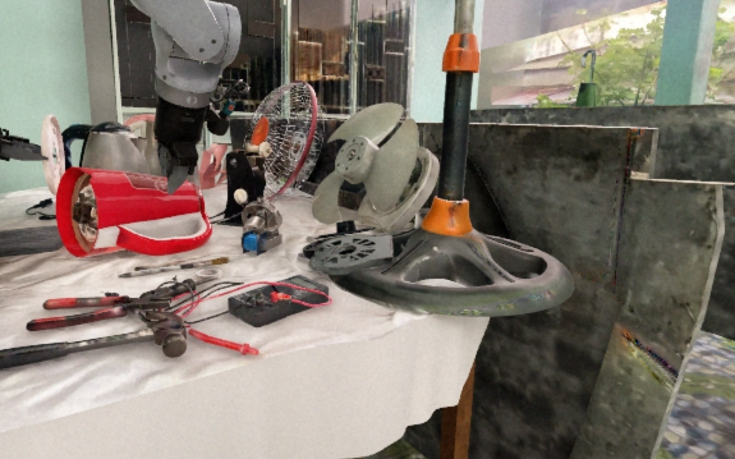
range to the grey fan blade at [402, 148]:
1160 mm
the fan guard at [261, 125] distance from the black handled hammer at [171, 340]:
1055 mm
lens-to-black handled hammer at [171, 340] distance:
553 mm
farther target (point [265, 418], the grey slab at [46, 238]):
the grey slab at [46, 238]
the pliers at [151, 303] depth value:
675 mm
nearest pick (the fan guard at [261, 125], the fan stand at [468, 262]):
the fan stand
